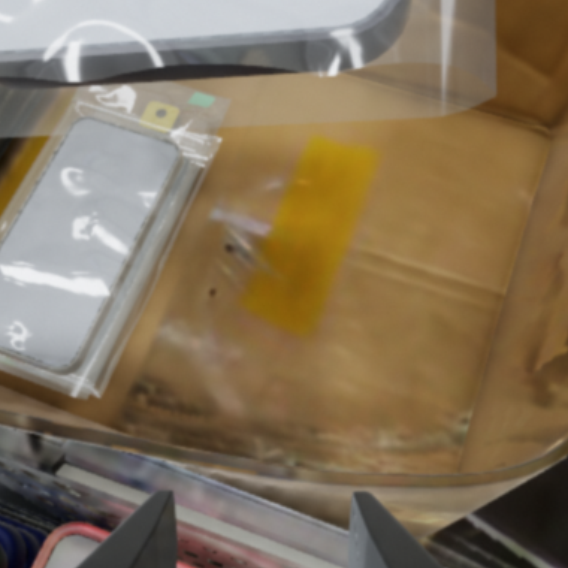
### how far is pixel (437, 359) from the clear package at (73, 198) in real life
230 mm

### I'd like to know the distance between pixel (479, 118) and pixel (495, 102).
15 mm

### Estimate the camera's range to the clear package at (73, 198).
386 mm

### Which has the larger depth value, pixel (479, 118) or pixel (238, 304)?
pixel (479, 118)

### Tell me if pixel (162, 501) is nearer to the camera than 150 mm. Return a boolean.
true

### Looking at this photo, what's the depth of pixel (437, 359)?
375 mm

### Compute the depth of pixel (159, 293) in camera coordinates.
389 mm

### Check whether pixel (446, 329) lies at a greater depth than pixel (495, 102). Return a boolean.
false

